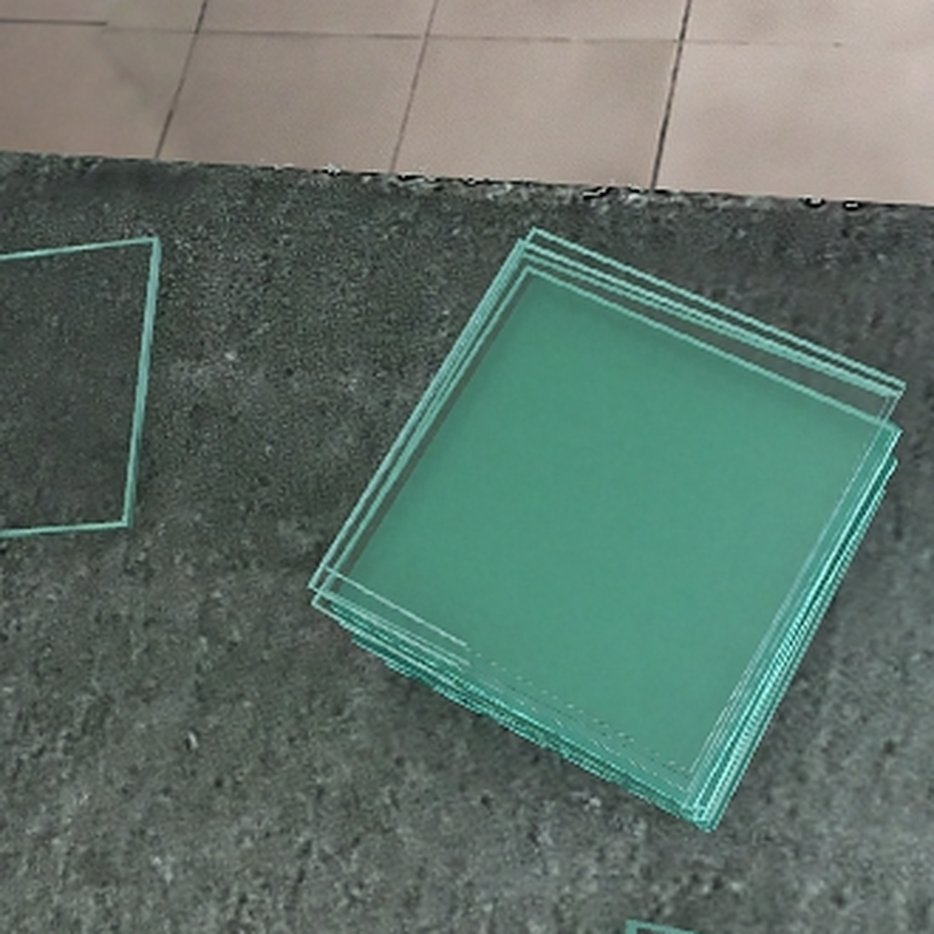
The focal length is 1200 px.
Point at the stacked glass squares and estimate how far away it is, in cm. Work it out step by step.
Location: (567, 558)
Endpoints: (497, 690), (700, 311)
Span in pixels = √((700 − 497)² + (690 − 311)²) = 430 px
Physical span ≈ 10.0 cm
Distance from the camera = focal length × physical span / span in pixels = 1200 × 10.0 / 430 = 27.9 cm
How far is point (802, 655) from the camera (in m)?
0.311
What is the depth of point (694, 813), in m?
0.267
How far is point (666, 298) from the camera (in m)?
0.283
